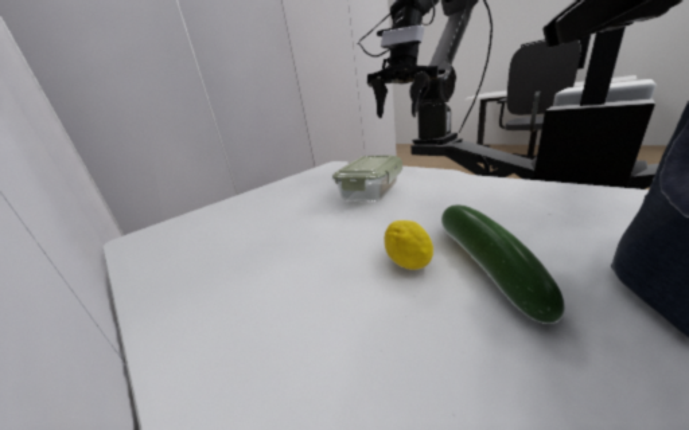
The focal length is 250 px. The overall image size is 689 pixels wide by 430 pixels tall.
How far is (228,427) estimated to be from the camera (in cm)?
15.6

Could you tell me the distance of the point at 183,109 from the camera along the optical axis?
896mm

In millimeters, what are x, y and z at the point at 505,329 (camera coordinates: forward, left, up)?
(190, -122, -87)

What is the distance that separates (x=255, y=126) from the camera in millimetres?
1062

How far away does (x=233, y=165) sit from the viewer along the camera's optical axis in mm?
1052

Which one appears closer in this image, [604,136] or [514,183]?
[514,183]

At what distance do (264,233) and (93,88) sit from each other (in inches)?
31.52

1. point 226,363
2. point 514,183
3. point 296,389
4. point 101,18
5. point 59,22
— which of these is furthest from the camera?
point 101,18

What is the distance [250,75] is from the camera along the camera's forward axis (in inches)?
39.55

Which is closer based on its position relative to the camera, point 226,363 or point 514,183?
point 226,363

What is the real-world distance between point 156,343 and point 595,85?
0.851m

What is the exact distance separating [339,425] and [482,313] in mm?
137

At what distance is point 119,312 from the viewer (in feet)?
0.898

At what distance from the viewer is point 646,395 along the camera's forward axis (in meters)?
0.141

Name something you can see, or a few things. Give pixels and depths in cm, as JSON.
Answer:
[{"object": "clear lunch box", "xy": [378, 186], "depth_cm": 42.9}, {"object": "green cucumber", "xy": [474, 229], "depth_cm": 25.4}, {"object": "yellow lemon", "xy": [404, 249], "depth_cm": 24.8}]

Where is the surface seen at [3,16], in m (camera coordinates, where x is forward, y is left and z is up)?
(0.608, 0.829, 0.482)

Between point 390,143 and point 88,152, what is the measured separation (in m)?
1.585

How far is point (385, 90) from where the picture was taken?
1.796 ft
